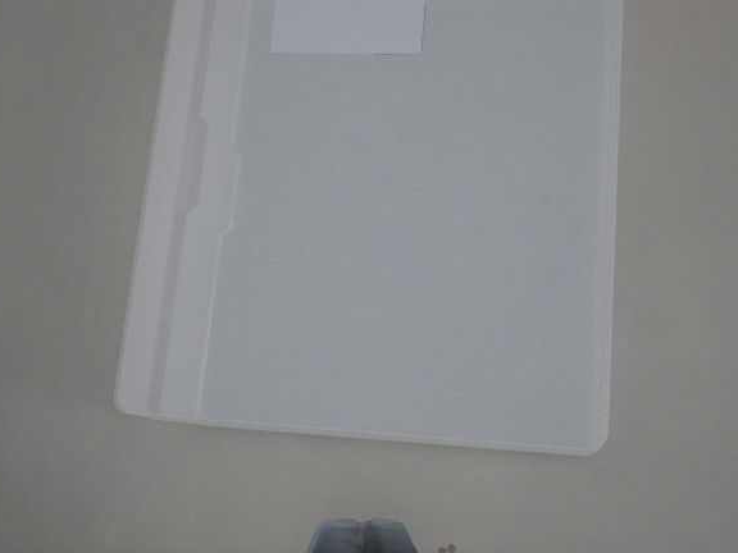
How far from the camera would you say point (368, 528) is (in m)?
0.113

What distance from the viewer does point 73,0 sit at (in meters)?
0.238

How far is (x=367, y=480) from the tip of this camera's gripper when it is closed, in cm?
7.1

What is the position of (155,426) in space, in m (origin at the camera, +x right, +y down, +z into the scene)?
(-0.048, 0.034, 0.206)

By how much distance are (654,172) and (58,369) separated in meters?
0.143

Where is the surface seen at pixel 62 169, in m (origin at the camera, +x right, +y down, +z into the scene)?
(-0.076, -0.027, 0.227)

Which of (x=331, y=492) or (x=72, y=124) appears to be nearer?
(x=331, y=492)

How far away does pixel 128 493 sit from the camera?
0.204 metres

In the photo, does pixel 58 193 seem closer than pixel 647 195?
No

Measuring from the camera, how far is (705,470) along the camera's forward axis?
0.587 feet

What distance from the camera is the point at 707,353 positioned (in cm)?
18.4

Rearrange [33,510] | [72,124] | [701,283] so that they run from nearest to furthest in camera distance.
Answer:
[701,283], [33,510], [72,124]

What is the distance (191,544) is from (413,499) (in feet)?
0.164

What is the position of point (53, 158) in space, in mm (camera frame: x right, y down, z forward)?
(-79, -30, 228)

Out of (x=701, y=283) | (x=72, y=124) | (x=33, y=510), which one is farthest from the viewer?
(x=72, y=124)

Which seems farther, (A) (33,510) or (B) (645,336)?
(A) (33,510)

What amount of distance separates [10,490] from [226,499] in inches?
2.06

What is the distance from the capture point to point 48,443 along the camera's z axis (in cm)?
21.1

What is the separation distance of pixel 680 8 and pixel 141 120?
0.130 metres

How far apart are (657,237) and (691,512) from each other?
0.187ft

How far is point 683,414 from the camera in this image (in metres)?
0.182

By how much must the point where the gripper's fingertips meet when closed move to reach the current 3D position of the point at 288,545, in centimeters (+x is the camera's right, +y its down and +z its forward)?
(-1.6, 1.7, 7.2)

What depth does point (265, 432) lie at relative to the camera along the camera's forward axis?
200mm

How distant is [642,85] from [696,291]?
4.8cm

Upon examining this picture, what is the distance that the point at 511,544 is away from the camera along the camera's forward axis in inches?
7.23

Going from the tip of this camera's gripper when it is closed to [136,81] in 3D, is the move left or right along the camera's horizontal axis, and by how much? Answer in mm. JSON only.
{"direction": "left", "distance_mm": 57}
